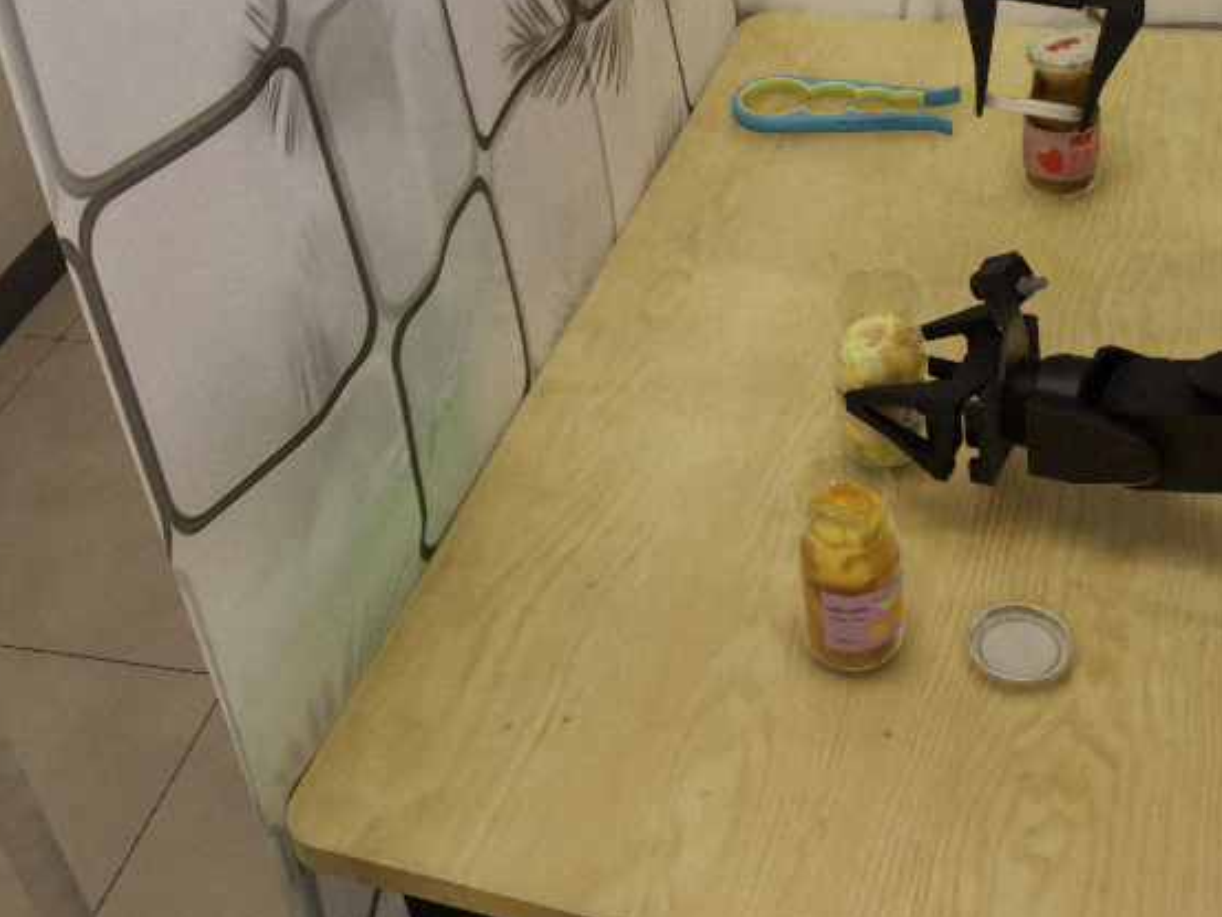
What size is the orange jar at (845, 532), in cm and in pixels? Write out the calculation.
True size: about 13.2 cm
Edges: (841, 450), (854, 671)
Apparent size = sqrt((854 - 841)^2 + (671 - 450)^2) = 221 px
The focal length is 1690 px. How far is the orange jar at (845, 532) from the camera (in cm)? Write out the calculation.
Distance from the camera = focal length * true size / apparent size = 1690 * 13.2 / 221 = 100.9 cm
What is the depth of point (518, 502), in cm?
114.4
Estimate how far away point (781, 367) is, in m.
1.232
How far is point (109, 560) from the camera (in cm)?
224.5
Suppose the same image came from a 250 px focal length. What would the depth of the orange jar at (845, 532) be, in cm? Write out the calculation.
Distance from the camera = focal length * true size / apparent size = 250 * 13.2 / 221 = 14.9 cm
